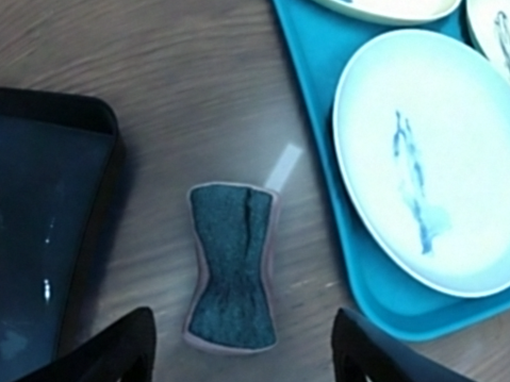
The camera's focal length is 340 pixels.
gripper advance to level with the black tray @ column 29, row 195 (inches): 4.2
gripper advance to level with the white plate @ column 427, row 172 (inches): 4.6
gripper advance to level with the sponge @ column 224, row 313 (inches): 2.4
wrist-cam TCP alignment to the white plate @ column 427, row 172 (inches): right: 4.5 and up: 0.5
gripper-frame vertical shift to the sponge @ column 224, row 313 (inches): down: 2.0
